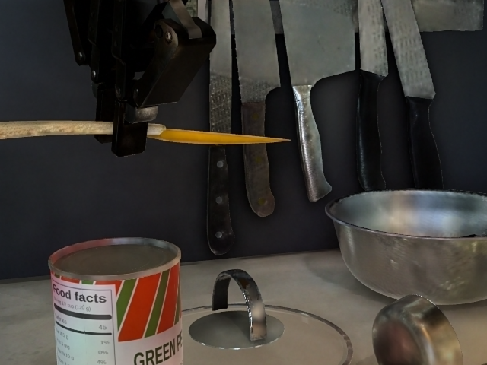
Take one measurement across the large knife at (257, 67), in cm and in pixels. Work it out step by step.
True size: about 4.4 cm
Endpoints: (237, 69), (278, 66)
Size in pixels = sqrt((278 - 237)^2 + (69 - 66)^2) = 41 px
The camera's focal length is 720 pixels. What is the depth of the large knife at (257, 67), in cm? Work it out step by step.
Depth = focal length * true size / size in pixels = 720 * 4.4 / 41 = 77.3 cm
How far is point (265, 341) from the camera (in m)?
0.515
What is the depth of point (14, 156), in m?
0.708
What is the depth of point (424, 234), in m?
0.759
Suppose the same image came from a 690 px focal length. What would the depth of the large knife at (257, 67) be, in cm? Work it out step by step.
Depth = focal length * true size / size in pixels = 690 * 4.4 / 41 = 74.0 cm
